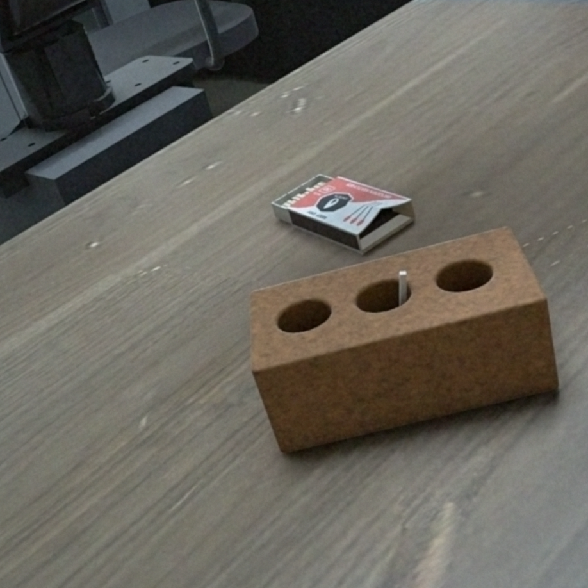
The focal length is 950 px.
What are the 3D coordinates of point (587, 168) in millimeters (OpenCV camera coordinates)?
(140, -60, 452)

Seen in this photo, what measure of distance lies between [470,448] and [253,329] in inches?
3.36

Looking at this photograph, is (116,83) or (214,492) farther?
(116,83)

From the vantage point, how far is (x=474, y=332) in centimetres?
31.2

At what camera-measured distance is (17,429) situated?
39.4 centimetres

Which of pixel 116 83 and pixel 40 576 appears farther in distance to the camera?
pixel 116 83

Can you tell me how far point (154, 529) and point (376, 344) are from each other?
9.8 centimetres

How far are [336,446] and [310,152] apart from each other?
0.258m

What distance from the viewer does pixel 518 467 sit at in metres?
0.302

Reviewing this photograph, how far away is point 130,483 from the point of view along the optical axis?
34.5 cm

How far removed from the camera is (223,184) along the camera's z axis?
54.6 centimetres

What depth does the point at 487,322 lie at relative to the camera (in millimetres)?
310

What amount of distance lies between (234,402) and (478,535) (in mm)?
121

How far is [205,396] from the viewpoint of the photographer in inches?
14.89

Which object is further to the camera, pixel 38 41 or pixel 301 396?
pixel 38 41

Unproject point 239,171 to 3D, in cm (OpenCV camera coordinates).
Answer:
(-3.2, -7.2, 55.6)

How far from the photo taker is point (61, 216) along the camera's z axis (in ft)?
1.867
